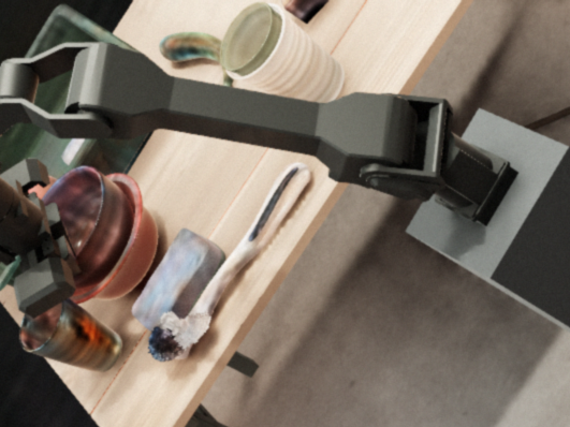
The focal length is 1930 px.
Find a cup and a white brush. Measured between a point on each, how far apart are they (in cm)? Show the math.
Cup: pixel (252, 23), depth ≈ 204.7 cm
White brush: pixel (174, 345), depth ≈ 202.4 cm
Difference in the image plane ≈ 35.2 cm
Depth difference = 204.7 − 202.4 = 2.3 cm
Total distance = √(difference in the image plane² + depth difference²) = √(35.2² + 2.3²) = 35.3 cm
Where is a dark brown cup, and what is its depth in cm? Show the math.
Pixel: (58, 341)
Edge pixels: (62, 362), (81, 306)
Size in pixels = √((81 − 62)² + (362 − 306)²) = 59 px
True size ≈ 6.5 cm
Distance from the camera = focal length × true size ÷ size in pixels = 1930 × 6.5 ÷ 59 = 212.6 cm
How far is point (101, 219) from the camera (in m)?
2.11
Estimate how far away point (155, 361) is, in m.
2.10
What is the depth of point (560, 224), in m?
1.78
